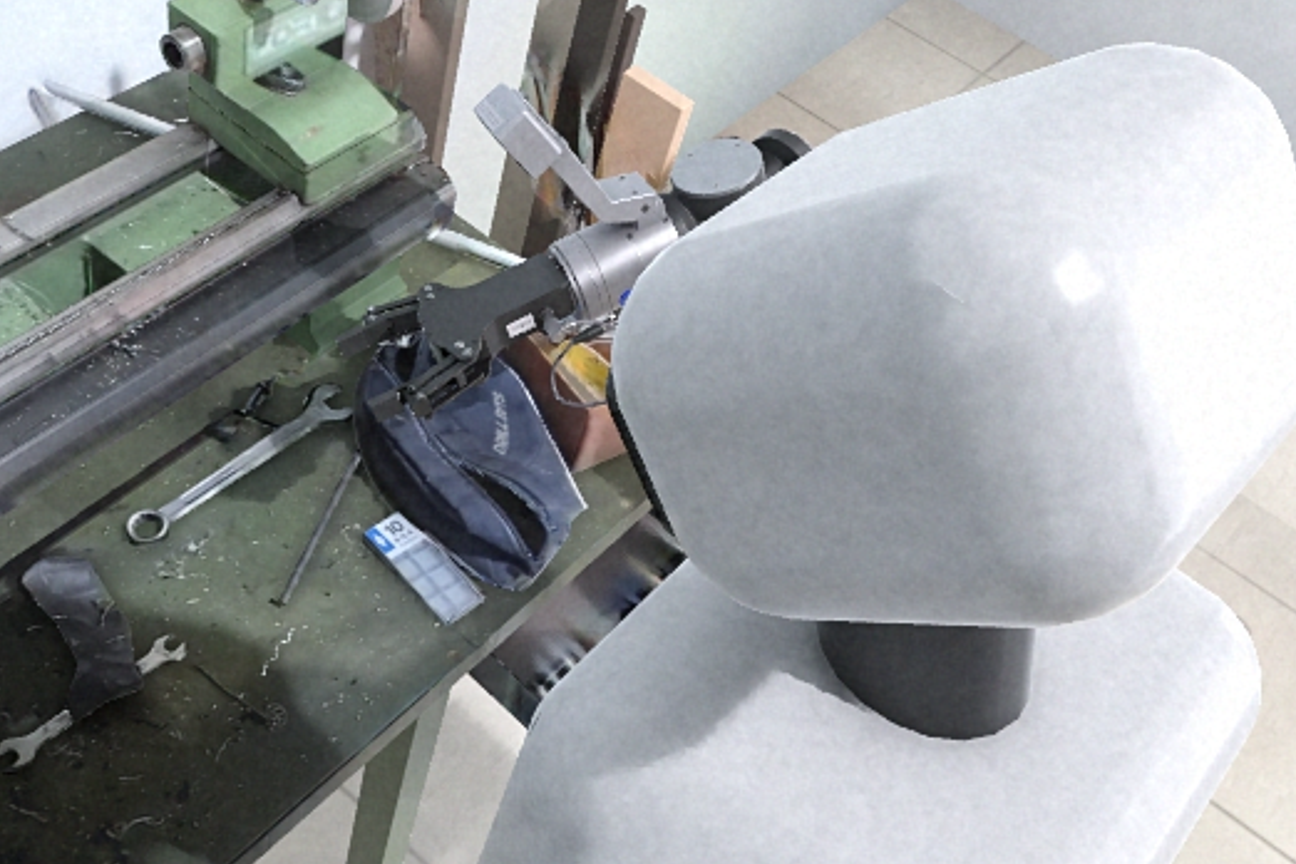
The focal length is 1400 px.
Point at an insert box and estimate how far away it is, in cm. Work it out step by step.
Location: (423, 569)
Opposite edges: (380, 524), (469, 613)
Size in pixels = √((469 − 380)² + (613 − 524)²) = 126 px
True size ≈ 9.9 cm
Depth = focal length × true size ÷ size in pixels = 1400 × 9.9 ÷ 126 = 110.0 cm
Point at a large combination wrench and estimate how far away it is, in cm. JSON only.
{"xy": [269, 445], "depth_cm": 109.3}
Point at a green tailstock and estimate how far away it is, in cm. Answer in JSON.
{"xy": [306, 105], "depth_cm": 100.0}
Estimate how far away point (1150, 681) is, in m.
0.486
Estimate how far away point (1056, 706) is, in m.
0.474
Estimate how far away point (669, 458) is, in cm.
38.4
